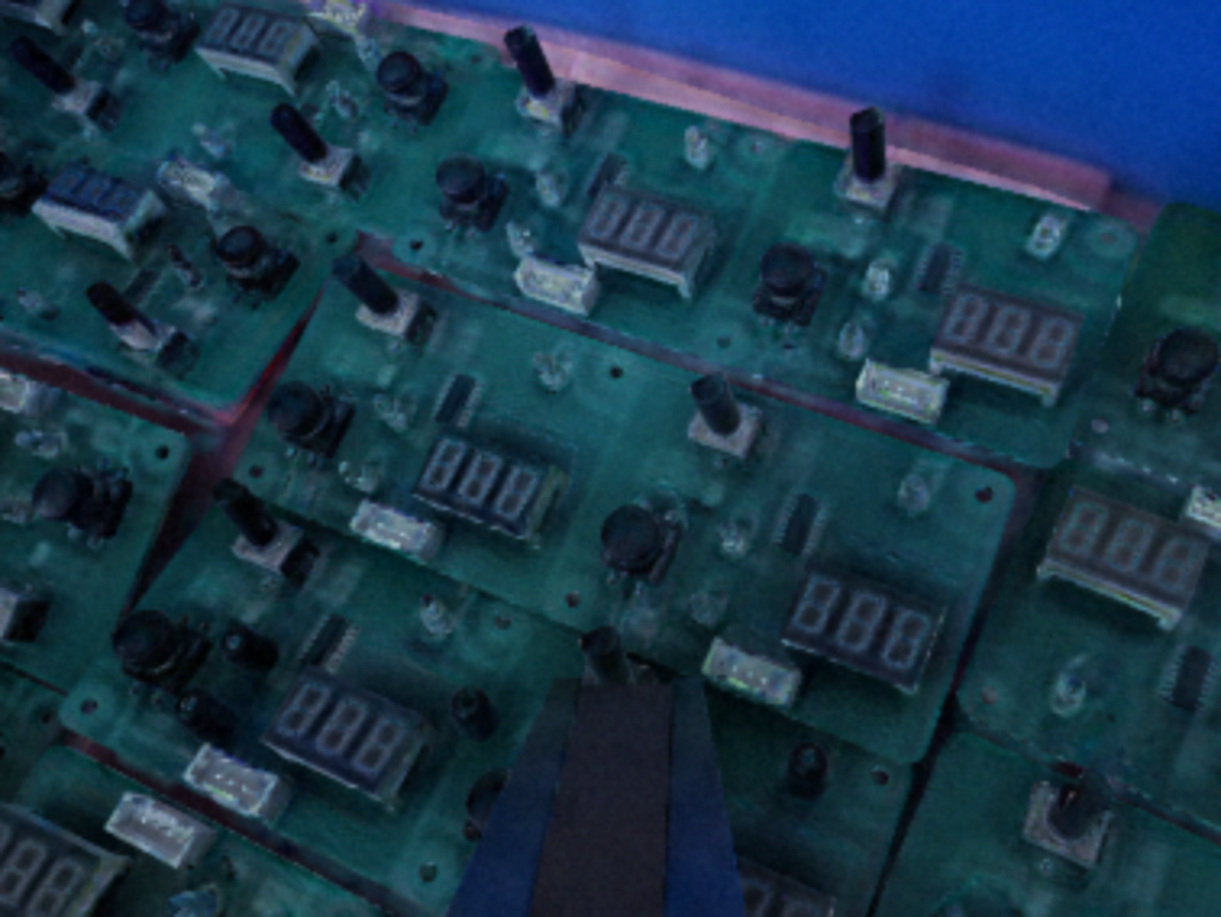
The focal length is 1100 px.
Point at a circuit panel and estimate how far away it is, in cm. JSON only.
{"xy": [867, 547], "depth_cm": 18.7}
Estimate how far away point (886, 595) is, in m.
0.173
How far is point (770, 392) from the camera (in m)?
0.207
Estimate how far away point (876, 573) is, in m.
0.185
